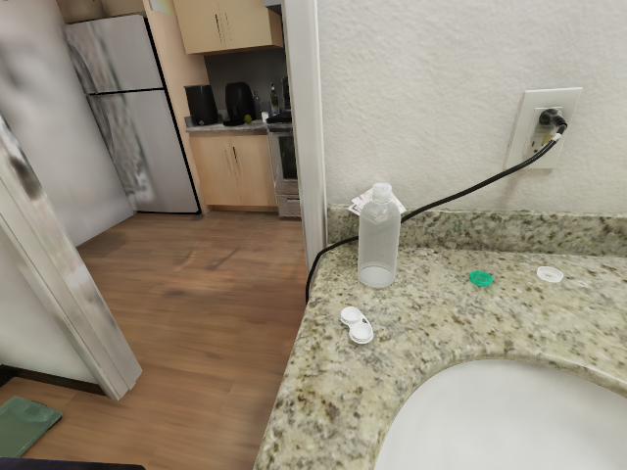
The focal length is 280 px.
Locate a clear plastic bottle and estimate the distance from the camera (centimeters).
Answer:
[378,222], 39.5 centimeters

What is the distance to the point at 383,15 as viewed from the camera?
1.328ft

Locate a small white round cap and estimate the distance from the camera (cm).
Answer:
[558, 274], 44.8 cm

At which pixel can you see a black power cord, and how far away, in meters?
[550,118], 0.397 meters

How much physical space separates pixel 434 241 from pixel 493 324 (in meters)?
0.194

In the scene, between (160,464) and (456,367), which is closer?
(456,367)

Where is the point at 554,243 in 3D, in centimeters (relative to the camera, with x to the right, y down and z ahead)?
(42.1, 1.5, 49.0)

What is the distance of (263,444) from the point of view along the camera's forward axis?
0.882ft

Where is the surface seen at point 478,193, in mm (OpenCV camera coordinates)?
(290, -73, 495)

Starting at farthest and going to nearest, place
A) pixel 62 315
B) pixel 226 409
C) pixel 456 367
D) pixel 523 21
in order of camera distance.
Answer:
pixel 226 409 → pixel 62 315 → pixel 523 21 → pixel 456 367

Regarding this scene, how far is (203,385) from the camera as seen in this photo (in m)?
1.244

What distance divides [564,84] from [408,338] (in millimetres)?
420

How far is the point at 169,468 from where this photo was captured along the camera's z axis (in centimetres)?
97.7

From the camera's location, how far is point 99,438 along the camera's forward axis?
108.0 centimetres

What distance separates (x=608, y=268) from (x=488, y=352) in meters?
0.303

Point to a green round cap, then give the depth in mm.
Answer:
(473, 277), 459 mm

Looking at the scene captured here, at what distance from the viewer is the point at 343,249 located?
0.563 m

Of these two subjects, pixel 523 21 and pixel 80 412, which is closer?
pixel 523 21

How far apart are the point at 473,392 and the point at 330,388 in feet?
0.644

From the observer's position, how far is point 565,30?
372mm

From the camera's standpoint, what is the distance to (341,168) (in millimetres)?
526
